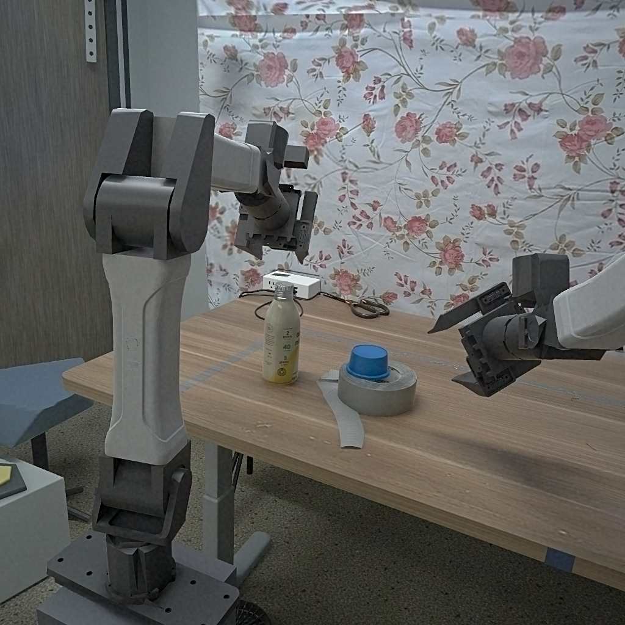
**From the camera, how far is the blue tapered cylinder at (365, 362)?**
Approx. 0.99 m

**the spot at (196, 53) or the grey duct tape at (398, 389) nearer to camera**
The grey duct tape at (398, 389)

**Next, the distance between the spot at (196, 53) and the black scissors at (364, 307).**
Approx. 1.58 m

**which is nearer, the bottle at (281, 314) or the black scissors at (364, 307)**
The bottle

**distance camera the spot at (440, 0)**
Approx. 1.25 m

